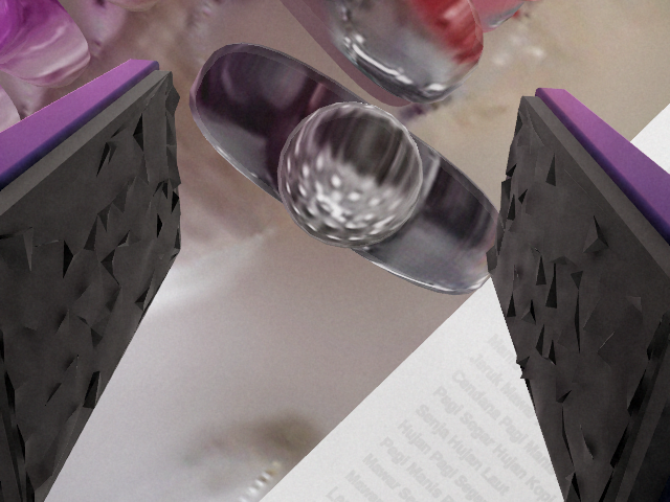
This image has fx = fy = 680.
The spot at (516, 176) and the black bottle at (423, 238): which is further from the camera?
black bottle at (423, 238)
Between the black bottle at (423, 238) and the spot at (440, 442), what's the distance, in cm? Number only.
11.9
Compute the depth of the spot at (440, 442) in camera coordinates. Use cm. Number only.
22.7
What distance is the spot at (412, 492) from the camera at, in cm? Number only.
23.0
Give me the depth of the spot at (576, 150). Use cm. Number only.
6.6
